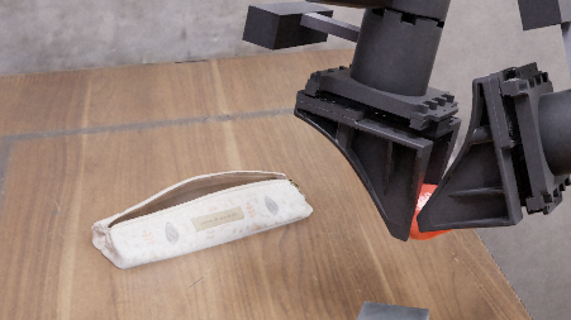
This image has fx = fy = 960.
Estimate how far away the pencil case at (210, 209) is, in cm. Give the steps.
Real span ≈ 21.2 cm
Edges: (92, 243), (297, 185)
Apparent span = sqrt((297 - 92)^2 + (243 - 185)^2) = 213 px
Depth = focal length * real span / apparent span = 960 * 21.2 / 213 = 95.5 cm
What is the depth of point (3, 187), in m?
1.05
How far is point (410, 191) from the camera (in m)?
0.68
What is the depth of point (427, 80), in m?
0.68
